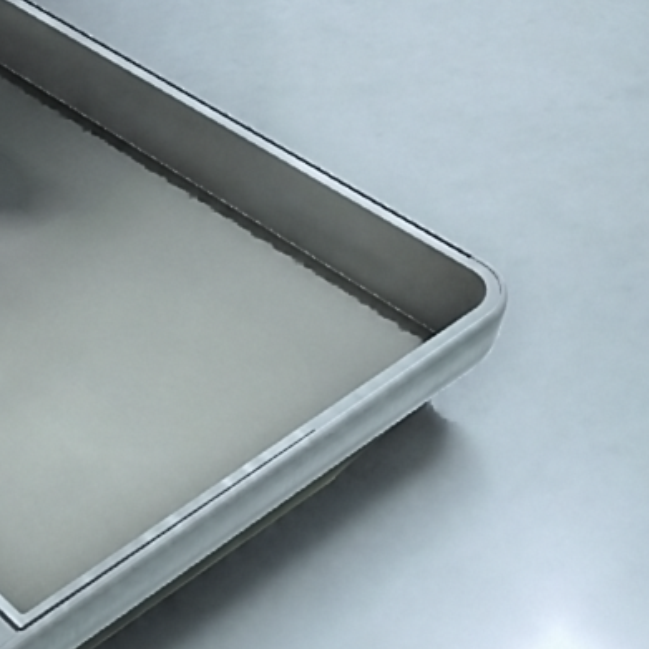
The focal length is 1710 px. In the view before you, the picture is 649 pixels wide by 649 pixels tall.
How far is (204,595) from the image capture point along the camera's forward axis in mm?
236

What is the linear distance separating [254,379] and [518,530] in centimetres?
4.4

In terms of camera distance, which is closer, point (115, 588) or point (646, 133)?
point (115, 588)

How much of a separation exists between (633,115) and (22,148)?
0.366 feet

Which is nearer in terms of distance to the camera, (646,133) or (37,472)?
(37,472)

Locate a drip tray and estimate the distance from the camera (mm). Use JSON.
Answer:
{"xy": [67, 394], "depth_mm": 251}

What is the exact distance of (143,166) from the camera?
0.294 meters

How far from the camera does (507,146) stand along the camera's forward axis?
0.314 meters

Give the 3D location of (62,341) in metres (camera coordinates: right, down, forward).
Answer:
(-0.040, 0.003, 0.260)

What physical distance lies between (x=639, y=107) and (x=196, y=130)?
0.087m

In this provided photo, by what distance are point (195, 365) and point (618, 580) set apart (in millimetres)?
69

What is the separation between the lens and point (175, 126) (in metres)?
0.291

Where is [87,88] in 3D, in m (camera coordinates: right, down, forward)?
(-0.042, -0.042, 0.305)

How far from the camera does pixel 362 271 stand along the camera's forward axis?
26.6 centimetres

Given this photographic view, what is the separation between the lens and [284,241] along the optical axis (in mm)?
277

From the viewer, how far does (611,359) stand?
269mm

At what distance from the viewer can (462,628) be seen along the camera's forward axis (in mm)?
230
